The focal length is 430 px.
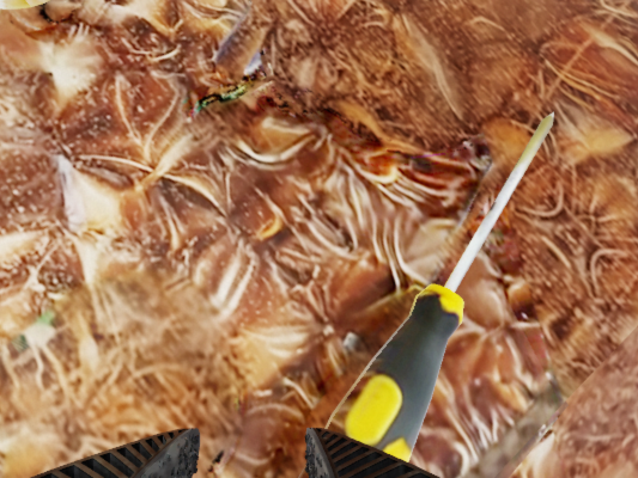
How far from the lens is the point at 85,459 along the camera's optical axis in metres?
0.089

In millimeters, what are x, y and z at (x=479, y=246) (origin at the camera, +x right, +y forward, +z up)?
(66, 181, -3)

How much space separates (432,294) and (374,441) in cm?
5.8

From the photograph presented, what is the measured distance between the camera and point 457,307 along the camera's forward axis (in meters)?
0.168

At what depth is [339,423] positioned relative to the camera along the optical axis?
14.9 cm

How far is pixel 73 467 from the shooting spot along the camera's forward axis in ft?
0.285

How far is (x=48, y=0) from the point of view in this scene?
192 mm

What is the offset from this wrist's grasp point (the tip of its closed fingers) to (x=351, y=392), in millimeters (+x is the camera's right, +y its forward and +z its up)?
(29, 42, 1)

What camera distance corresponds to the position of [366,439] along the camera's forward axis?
0.144m

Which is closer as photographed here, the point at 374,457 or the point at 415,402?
the point at 374,457

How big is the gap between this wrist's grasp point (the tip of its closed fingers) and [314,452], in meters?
0.023

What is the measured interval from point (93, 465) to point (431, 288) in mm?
126

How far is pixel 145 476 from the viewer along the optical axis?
0.084 m

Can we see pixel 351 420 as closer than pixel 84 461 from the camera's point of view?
No

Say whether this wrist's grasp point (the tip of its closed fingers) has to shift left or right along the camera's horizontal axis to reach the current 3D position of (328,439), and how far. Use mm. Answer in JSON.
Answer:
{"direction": "right", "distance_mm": 20}

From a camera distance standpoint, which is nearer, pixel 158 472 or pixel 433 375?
pixel 158 472

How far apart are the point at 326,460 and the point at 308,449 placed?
1.9cm

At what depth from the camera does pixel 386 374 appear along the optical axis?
0.508 feet

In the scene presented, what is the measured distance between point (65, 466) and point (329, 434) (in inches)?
2.24

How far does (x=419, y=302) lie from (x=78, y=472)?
124mm

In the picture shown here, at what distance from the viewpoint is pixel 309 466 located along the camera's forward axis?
0.108 meters

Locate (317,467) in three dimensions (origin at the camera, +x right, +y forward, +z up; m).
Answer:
(0.000, 0.097, -0.051)

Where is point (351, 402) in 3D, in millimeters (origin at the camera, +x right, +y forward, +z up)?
(11, 154, -58)

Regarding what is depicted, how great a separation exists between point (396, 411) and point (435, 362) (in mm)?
24

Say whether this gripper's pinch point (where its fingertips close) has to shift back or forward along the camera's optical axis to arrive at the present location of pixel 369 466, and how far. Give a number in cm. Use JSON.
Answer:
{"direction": "back", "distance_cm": 2.8}
